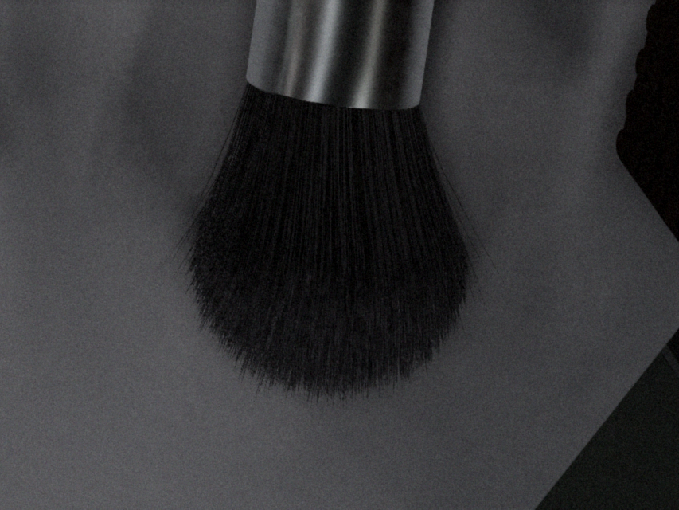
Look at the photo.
Work out how far point <638, 115> is from point <299, 160>. [inches]
1.5 inches
Between point <392, 39> and point <378, 485>, which is further from where the shot was taken?
Point <378, 485>
Which of point <186, 495> and point <84, 1> is at the front, depth-wise?
Point <84, 1>
Work out how far the thick black makeup brush at pixel <357, 222> is from the camera's viewpoint. [inches]
3.4 inches
depth of point <299, 160>
[inches]
3.3 inches
Let me know the depth of point <638, 115>. [inches]
3.5 inches
